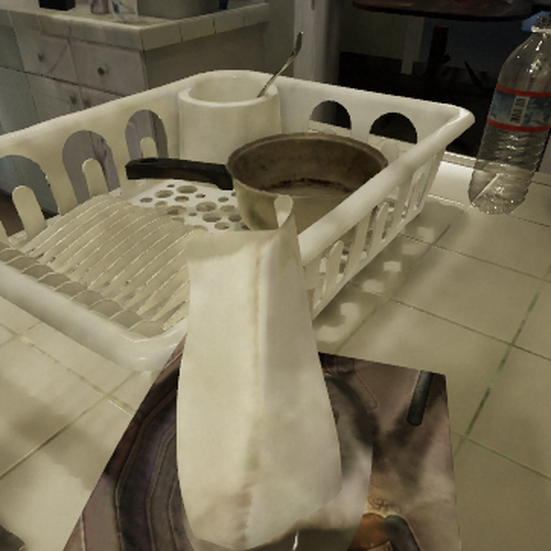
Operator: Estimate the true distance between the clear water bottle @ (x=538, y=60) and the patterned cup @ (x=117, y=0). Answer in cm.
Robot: As the crow flies, the clear water bottle @ (x=538, y=60) to the patterned cup @ (x=117, y=0) is 140.1 cm.
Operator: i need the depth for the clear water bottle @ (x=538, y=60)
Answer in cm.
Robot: Relative to the camera, the clear water bottle @ (x=538, y=60) sits at a depth of 49.4 cm.
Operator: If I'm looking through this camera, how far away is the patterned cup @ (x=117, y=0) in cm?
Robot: The patterned cup @ (x=117, y=0) is at a depth of 153.9 cm.
